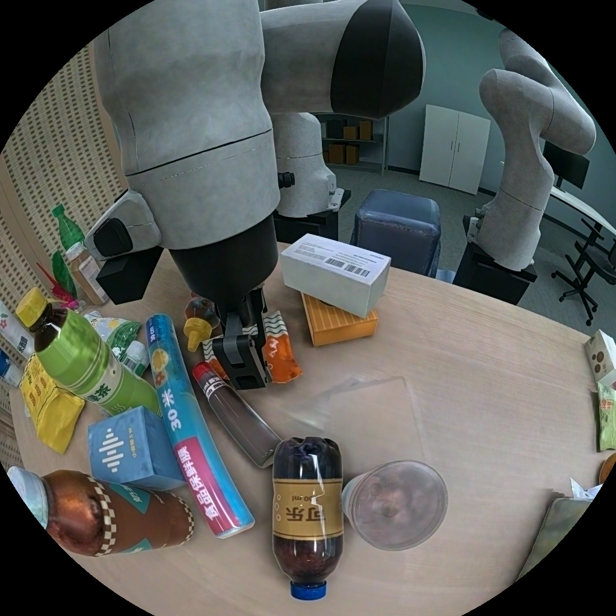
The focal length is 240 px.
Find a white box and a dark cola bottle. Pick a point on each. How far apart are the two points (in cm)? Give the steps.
White box: pixel (363, 282), depth ≈ 24.2 cm
Dark cola bottle: pixel (304, 501), depth ≈ 13.2 cm
Offset across the image ≈ 17.8 cm
Depth offset = 24.2 - 13.2 = 11.0 cm
Total distance = √(offset across the image² + depth offset²) = √(17.8² + 11.0²) = 20.9 cm
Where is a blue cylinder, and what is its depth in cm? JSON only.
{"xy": [196, 471], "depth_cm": 15.8}
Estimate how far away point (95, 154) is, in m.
0.399
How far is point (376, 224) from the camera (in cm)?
49.5
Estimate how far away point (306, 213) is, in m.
0.514
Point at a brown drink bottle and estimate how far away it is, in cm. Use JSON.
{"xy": [132, 506], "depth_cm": 9.1}
